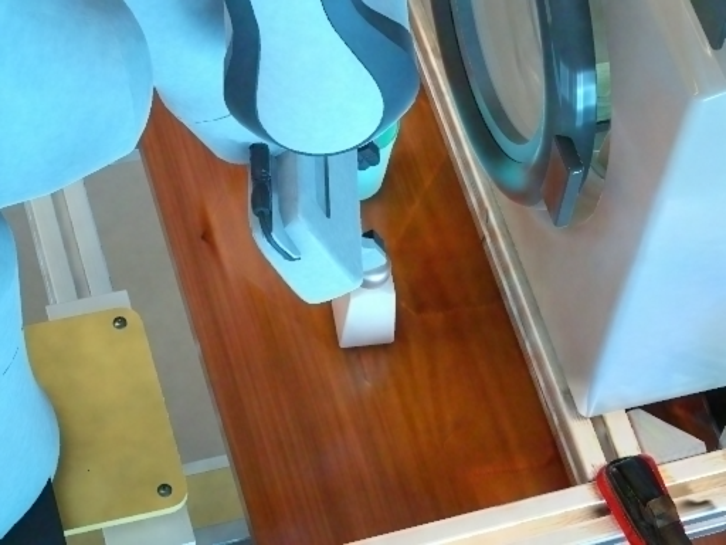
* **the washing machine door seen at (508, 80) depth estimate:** 5 feet.
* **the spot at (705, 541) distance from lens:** 5 feet.
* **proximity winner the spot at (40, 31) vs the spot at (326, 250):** The spot at (40, 31).
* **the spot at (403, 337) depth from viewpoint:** 5 feet.
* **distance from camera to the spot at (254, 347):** 5 feet.
